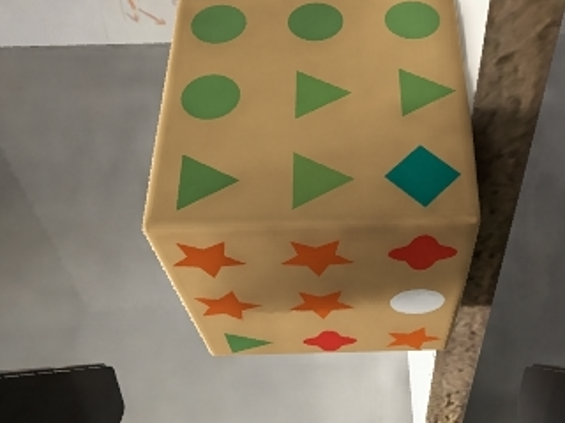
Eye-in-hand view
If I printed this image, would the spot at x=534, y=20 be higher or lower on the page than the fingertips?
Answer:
The spot at x=534, y=20 is higher in the image.
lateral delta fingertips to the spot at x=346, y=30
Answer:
About 0.5 centimeters right, I think.
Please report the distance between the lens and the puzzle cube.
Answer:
Looks like 11.9 centimeters.
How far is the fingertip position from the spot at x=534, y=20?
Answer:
7.3 centimeters away.
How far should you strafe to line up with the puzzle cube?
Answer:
Estimate: 0.7 centimeters left.
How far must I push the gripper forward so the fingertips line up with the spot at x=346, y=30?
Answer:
4.7 centimeters from the fingertips.
